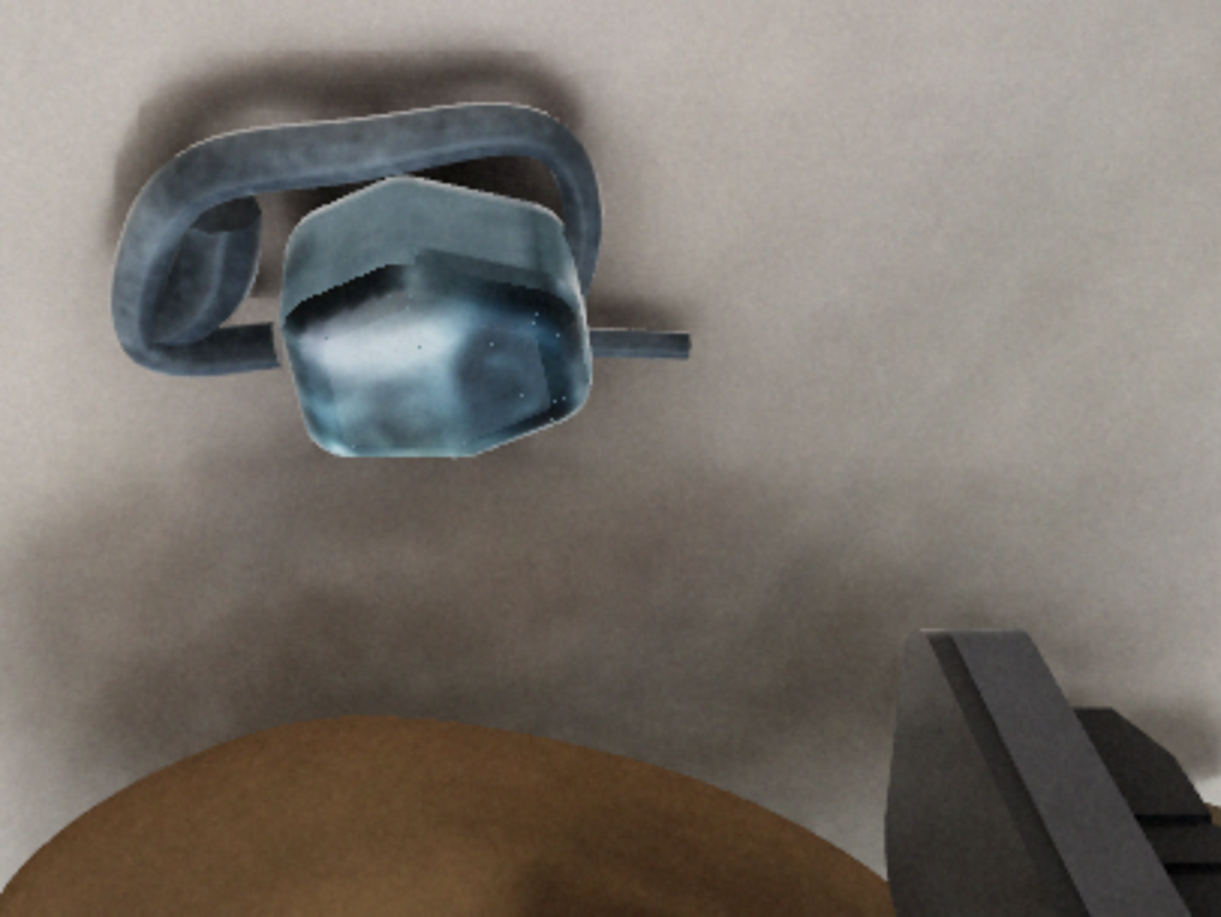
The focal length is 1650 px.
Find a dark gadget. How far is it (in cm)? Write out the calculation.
Pixel: (446, 275)
Edge pixels: (111, 320), (598, 264)
Span in the image = sqrt((598 - 111)**2 + (320 - 264)**2) = 490 px
True span ~ 5.7 cm
Depth = focal length * true span / span in the image = 1650 * 5.7 / 490 = 19.2 cm
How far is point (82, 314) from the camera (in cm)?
20.6
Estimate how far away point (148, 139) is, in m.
0.189
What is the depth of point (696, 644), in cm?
25.0
